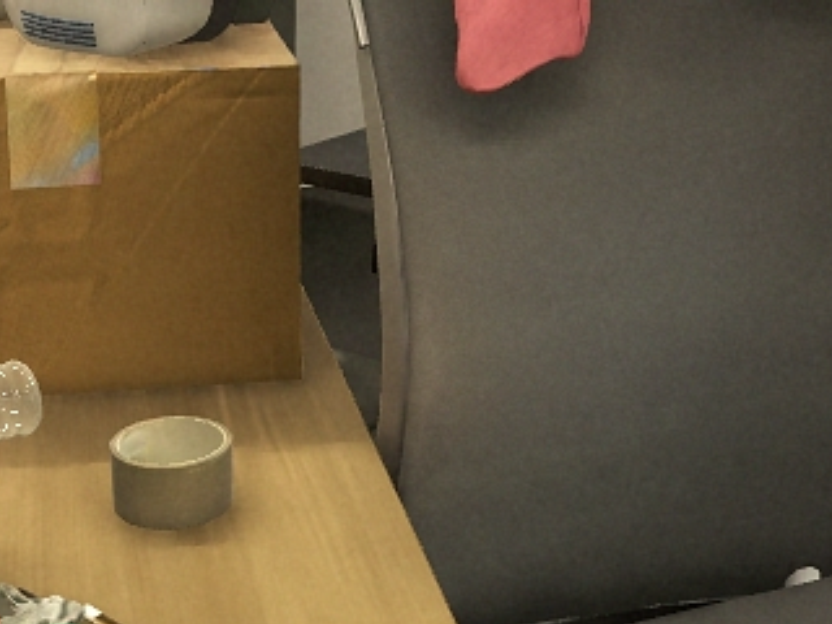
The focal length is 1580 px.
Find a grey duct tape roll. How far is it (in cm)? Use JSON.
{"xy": [180, 474], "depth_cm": 106.8}
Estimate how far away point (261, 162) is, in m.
1.235
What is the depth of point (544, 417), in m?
1.194
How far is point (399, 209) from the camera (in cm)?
114.6
